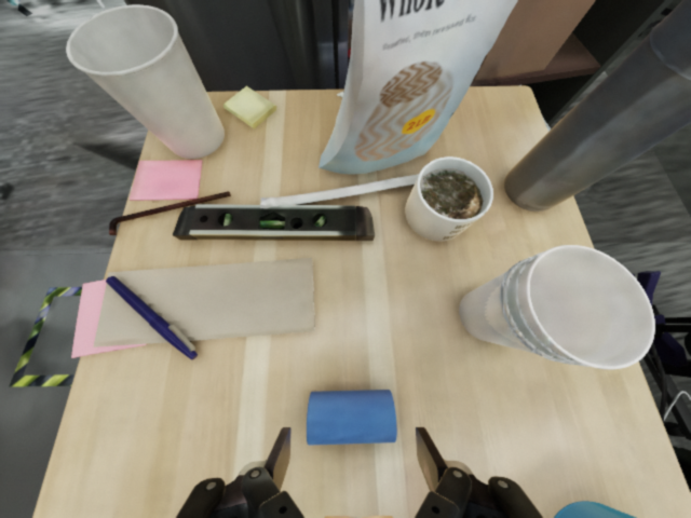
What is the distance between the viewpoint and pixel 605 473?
21.3cm

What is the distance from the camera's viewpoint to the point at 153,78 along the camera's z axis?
21.8 cm

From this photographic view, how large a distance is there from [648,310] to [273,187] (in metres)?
0.355

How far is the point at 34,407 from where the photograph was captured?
3.542 feet

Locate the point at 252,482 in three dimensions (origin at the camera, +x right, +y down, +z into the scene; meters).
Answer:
(-0.044, 0.105, 0.108)

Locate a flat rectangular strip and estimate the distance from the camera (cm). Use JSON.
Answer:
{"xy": [177, 295], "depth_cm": 25.8}

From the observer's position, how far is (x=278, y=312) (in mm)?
253

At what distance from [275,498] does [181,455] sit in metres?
0.192

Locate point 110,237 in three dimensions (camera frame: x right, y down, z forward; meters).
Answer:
(-1.396, -0.125, 1.357)

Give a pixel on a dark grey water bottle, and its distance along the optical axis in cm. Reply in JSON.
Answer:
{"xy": [622, 126], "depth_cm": 18.4}

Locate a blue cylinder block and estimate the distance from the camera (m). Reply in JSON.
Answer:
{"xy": [323, 425], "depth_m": 0.190}

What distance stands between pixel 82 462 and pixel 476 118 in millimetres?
614

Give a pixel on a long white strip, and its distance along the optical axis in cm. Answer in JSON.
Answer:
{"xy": [323, 195], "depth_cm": 28.5}

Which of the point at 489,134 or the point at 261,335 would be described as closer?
the point at 261,335

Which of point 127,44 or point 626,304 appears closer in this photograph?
point 626,304

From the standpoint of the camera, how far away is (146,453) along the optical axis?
0.215 m

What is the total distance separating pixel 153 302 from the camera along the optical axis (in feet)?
0.836

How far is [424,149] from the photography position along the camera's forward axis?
30.3cm

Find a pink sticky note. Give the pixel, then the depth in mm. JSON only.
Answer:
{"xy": [164, 179], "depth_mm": 306}

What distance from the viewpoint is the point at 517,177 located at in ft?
0.916

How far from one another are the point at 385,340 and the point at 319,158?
0.255 m

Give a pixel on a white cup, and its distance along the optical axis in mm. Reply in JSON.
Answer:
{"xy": [117, 55], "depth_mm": 252}
